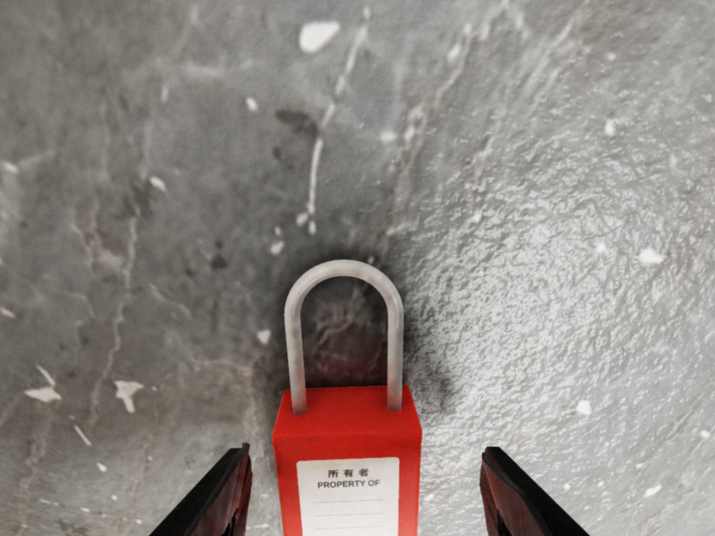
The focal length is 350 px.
> How far is pixel (487, 458) from me, looking through this camera? Say it as you would aloud.
ninety millimetres
> How far do you reckon pixel (662, 361) is from pixel (487, 458)? Say it as you would aloud.
sixty-seven millimetres
> Between pixel (455, 67) and pixel (662, 361), which is nearer the lens?
pixel (455, 67)
